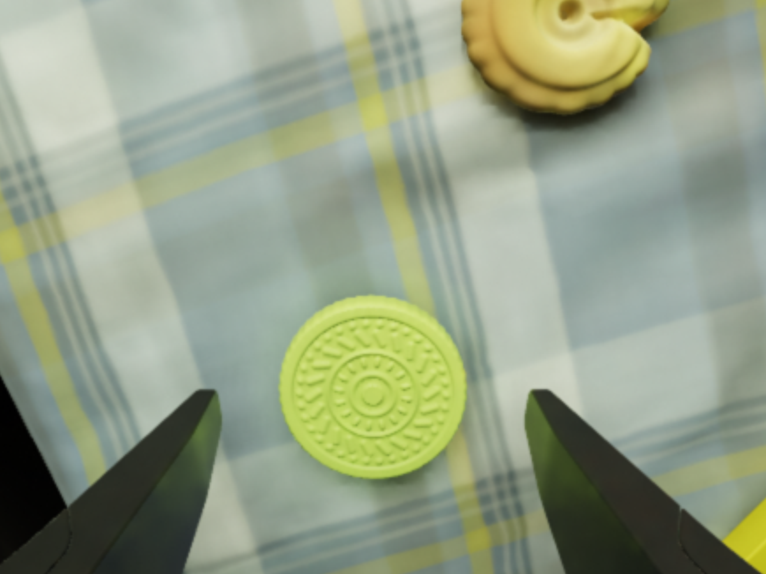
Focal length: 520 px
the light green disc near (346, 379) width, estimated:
43 mm.
